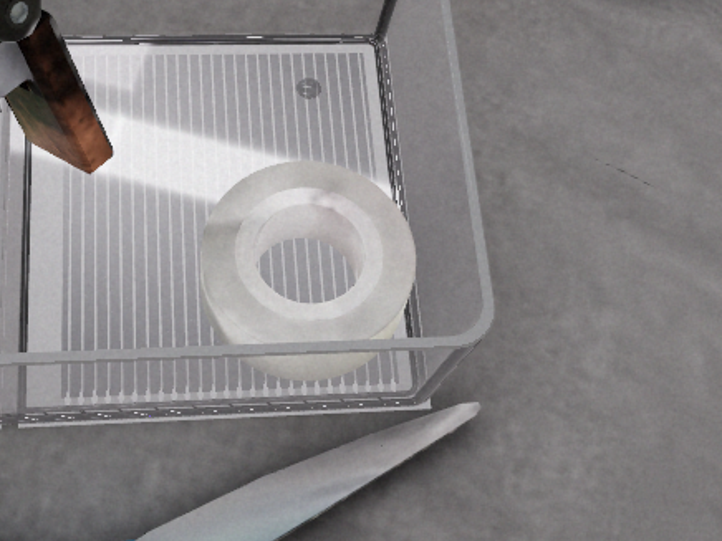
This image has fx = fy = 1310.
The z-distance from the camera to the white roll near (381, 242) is 32.8 centimeters.
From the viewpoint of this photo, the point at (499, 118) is 37.9 centimeters away.
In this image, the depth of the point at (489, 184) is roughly 36.7 centimeters.
